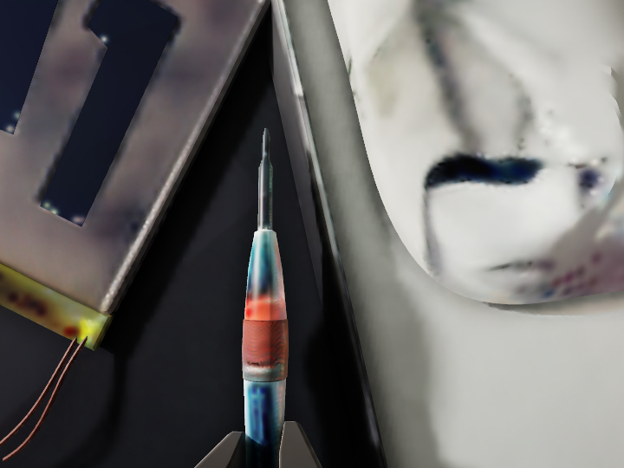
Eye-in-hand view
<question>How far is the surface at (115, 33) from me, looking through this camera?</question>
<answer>10.9cm.</answer>
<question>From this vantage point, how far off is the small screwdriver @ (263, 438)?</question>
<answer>9.4cm.</answer>
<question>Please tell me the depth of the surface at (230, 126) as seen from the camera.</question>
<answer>11.5cm.</answer>
